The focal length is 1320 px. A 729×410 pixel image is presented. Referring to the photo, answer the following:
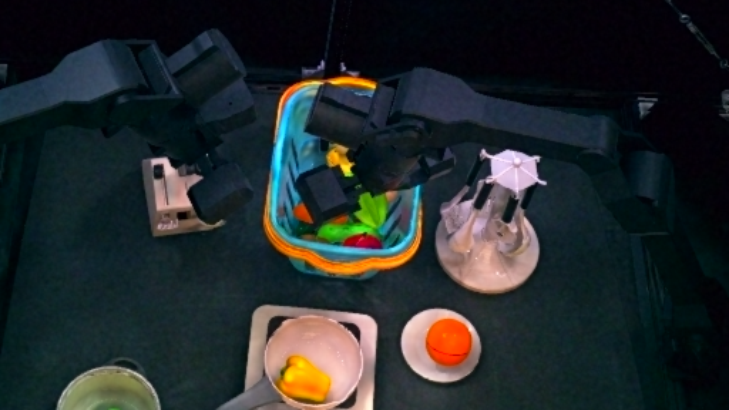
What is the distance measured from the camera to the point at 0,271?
1.642m

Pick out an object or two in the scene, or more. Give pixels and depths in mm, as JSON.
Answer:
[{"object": "toy skimmer", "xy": [449, 219], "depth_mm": 1698}, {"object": "toy serving spoon", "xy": [464, 238], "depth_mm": 1663}, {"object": "yellow toy food", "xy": [296, 372], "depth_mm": 1522}, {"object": "orange toy fruit", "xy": [456, 336], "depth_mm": 1599}]

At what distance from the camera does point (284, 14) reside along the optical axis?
1.722m

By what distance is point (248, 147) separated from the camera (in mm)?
1780

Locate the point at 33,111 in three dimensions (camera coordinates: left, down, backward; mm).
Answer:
(305, -86, -1214)

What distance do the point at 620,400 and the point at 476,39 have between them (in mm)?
514

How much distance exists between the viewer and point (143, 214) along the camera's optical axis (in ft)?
5.600

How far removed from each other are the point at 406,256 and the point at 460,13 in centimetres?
35.7

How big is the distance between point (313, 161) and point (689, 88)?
0.558 meters

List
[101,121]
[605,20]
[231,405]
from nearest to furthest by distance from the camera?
[101,121] → [231,405] → [605,20]

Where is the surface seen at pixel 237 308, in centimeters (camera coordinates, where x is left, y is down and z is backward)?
(16.0, 13.0, -165.3)

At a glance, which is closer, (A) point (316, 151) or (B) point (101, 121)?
(B) point (101, 121)

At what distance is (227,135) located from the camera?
1.785 metres

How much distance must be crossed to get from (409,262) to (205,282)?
10.44 inches

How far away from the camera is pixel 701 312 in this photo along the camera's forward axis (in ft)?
5.007

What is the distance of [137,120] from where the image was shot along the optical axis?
4.237 ft

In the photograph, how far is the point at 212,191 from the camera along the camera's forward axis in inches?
53.75
